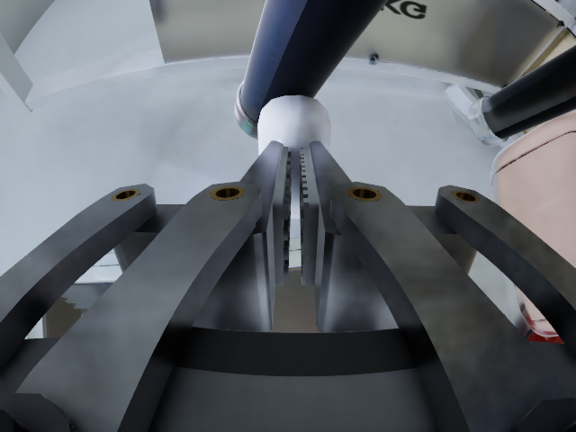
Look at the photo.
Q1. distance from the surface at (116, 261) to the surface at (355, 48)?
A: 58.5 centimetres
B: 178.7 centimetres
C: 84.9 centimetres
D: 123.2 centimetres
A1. C

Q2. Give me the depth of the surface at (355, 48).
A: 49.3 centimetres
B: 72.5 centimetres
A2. B

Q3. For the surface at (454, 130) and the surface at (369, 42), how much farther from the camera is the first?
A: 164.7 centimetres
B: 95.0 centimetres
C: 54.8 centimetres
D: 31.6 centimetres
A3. D

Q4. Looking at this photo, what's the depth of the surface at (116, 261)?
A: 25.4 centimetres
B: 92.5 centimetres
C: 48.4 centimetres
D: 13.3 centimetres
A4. C

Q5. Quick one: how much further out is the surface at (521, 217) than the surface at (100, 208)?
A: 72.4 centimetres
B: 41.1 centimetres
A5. B

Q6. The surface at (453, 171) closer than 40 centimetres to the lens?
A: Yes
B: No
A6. B

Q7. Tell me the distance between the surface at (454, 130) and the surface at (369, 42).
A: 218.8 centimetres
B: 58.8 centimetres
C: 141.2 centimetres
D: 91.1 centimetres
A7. B

